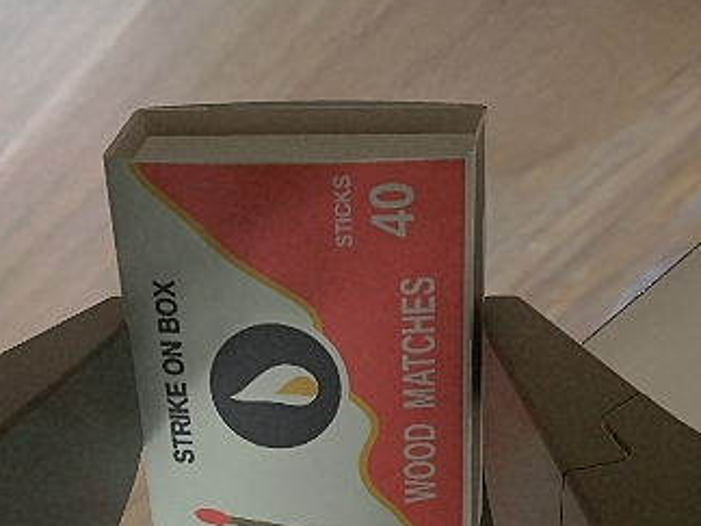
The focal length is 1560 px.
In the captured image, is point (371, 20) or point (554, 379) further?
point (371, 20)

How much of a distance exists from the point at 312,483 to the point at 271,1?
119 millimetres

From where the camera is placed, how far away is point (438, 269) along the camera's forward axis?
15.4cm

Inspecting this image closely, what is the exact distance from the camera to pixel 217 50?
27.2 centimetres

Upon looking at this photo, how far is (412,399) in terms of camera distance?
163 millimetres

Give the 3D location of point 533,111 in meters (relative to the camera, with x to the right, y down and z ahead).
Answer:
(0.033, -0.027, 0.277)

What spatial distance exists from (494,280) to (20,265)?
0.090 m

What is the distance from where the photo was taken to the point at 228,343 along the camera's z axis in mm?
159

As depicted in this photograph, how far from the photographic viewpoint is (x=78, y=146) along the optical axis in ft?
0.933

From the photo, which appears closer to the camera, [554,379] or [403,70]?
[554,379]

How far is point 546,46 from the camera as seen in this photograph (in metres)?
0.270

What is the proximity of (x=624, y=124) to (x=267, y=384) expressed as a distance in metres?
0.135

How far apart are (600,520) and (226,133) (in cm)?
6.6

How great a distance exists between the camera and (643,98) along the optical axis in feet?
0.902

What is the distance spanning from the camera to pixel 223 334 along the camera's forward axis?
0.520 ft

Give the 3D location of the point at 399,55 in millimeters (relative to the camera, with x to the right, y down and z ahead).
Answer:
(9, -36, 272)

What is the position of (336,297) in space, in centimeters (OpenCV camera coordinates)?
(-0.1, 0.3, 15.5)

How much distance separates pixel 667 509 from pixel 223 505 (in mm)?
74

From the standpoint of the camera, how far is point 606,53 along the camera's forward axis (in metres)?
0.270

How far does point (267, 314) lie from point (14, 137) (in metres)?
0.140
